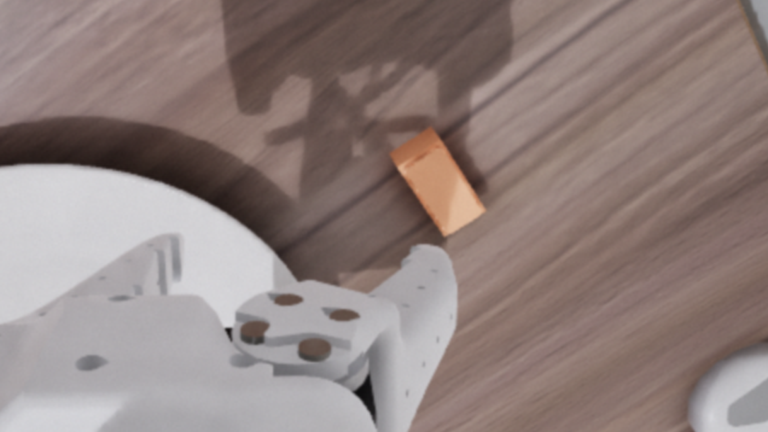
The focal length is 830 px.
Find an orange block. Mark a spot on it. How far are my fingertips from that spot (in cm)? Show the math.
Where the fingertips would meet: at (249, 241), depth ≈ 21.0 cm
Orange block: at (448, 180), depth ≈ 26.0 cm
Ahead = object depth − fingertip depth = 26.0 − 21.0 = 5.0 cm
Right of the fingertips ≈ 6.0 cm
Down from the fingertips ≈ -1.1 cm
Distance = √(ahead² + right² + down²) = √(5.0² + 6.0² + (-1.1)²) = 7.9 cm
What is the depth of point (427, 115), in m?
0.263
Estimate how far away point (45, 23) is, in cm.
23.4
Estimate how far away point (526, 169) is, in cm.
27.6
